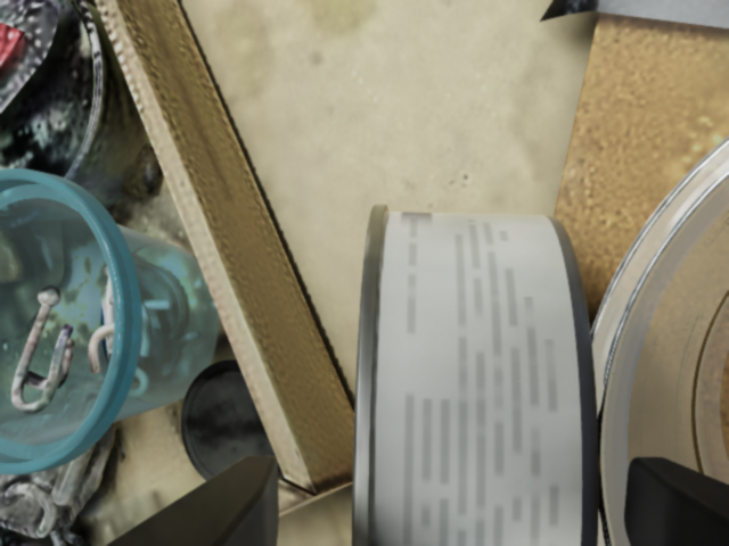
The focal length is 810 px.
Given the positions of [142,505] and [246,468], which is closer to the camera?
[246,468]

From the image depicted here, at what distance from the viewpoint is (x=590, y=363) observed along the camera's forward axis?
0.114 metres

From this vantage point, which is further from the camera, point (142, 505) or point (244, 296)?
point (142, 505)

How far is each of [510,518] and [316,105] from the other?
16.5cm

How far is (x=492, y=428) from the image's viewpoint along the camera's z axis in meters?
0.111

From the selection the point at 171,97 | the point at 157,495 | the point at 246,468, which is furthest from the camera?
the point at 157,495

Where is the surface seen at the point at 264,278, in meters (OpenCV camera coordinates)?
(-0.028, 0.001, 0.228)

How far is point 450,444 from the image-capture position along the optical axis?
0.364 feet

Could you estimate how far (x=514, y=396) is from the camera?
11.2 cm

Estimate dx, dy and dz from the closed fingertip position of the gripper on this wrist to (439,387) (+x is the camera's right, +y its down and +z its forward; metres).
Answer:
(-0.001, -0.014, 0.005)

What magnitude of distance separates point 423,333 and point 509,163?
0.111 metres

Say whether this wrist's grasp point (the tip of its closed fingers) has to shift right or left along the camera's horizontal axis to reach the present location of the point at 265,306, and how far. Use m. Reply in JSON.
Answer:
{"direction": "left", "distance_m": 0.038}

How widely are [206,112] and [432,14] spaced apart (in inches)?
2.91

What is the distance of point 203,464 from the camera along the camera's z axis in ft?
0.793

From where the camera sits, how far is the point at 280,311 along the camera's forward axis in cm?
22.6

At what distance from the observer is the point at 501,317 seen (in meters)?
0.118

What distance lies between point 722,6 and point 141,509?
0.219 meters

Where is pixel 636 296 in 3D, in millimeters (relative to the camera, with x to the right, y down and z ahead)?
(38, 3, 115)

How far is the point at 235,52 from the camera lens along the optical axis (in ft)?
0.861

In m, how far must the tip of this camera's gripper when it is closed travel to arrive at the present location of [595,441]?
0.021

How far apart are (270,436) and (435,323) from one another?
9.9cm

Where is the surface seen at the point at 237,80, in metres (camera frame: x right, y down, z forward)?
(-0.041, -0.062, 0.262)

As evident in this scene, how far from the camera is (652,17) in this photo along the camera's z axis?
0.592 ft

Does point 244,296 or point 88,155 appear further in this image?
point 88,155

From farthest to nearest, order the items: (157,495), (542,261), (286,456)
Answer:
1. (157,495)
2. (286,456)
3. (542,261)

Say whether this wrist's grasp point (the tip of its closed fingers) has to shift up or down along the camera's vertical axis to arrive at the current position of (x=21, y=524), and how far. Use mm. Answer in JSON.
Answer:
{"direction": "down", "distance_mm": 52}
